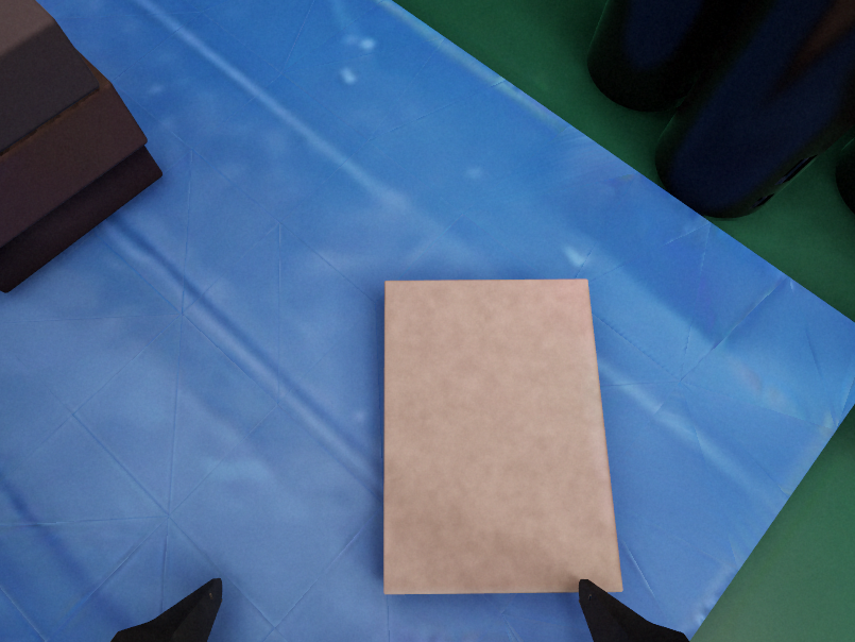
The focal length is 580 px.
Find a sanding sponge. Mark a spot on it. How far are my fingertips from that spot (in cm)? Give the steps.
Where the fingertips would meet: at (402, 573), depth ≈ 16.9 cm
Sanding sponge: at (511, 496), depth ≈ 16.9 cm
Ahead = object depth - fingertip depth = 16.9 - 16.9 = 0.0 cm
Right of the fingertips ≈ 3.2 cm
Down from the fingertips ≈ -2.2 cm
Total distance = √(ahead² + right² + down²) = √(0.0² + 3.2² + (-2.2)²) = 3.9 cm
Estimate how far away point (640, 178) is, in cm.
22.9
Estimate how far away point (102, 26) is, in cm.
25.3
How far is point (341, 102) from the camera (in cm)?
24.0
